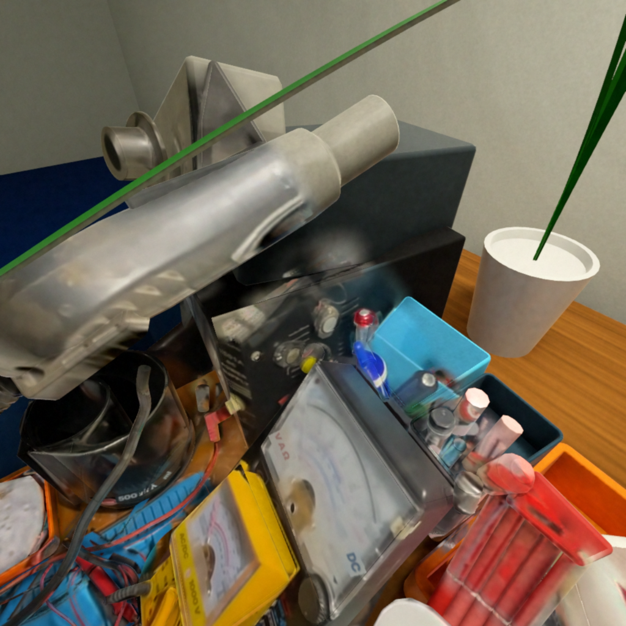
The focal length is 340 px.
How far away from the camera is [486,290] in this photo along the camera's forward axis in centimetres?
33.9

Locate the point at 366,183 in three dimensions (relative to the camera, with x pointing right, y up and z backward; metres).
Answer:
(0.030, 0.072, -0.193)

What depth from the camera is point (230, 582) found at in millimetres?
160

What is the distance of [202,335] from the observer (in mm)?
239

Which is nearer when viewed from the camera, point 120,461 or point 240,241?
point 240,241

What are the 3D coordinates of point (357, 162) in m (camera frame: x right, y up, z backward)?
(0.017, 0.056, -0.128)

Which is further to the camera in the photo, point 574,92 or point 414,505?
point 574,92

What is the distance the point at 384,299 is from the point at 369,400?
0.077 metres

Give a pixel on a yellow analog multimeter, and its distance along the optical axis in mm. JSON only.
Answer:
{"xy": [213, 553], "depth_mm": 172}

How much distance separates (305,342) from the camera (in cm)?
23.1

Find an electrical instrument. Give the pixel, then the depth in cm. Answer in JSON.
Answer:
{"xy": [349, 513], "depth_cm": 14.9}

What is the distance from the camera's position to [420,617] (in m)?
0.108

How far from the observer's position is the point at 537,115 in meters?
0.410

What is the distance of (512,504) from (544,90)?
0.460 meters

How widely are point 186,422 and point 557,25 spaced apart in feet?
1.780

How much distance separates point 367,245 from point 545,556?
16.8 cm

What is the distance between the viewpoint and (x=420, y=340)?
8.92 inches

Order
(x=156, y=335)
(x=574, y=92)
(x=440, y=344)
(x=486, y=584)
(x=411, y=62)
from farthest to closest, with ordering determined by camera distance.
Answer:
1. (x=156, y=335)
2. (x=411, y=62)
3. (x=574, y=92)
4. (x=440, y=344)
5. (x=486, y=584)

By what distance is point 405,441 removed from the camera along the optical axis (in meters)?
0.169
